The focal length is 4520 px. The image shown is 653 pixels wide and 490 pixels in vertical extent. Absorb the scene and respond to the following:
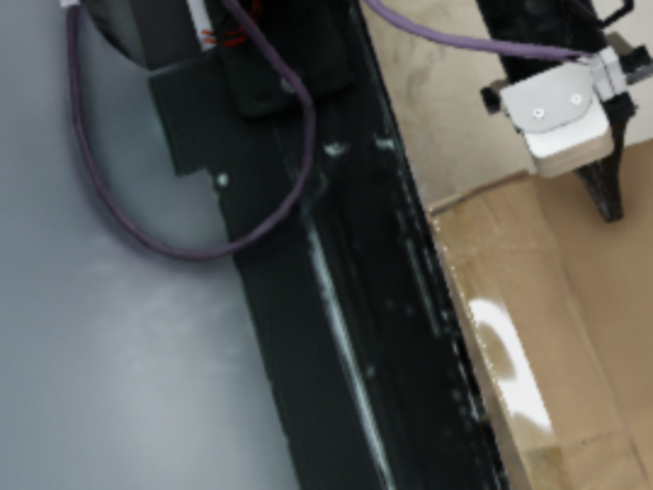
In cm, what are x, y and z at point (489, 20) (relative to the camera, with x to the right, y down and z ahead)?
(8.6, -11.9, 238.6)

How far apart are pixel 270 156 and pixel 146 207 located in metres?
0.078

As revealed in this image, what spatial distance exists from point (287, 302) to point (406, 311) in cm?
6.9

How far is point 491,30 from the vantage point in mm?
2389

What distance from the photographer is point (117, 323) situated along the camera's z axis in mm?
2604

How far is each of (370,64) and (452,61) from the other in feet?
0.172

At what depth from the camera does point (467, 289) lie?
8.084 feet

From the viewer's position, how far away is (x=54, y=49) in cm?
266.6

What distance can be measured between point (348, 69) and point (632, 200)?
0.731 feet

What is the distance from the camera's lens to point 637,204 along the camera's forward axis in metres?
2.479

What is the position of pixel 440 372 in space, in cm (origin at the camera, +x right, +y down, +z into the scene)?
(6.5, 7.2, 256.4)

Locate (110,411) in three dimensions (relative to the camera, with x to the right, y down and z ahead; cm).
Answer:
(-12.4, 9.5, 258.7)

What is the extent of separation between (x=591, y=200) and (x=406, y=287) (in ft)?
0.502

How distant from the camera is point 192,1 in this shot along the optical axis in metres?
2.661

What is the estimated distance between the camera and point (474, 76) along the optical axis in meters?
2.621

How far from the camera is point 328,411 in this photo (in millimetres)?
2564

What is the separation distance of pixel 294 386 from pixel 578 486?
222mm

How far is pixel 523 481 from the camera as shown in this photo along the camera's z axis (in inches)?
99.90
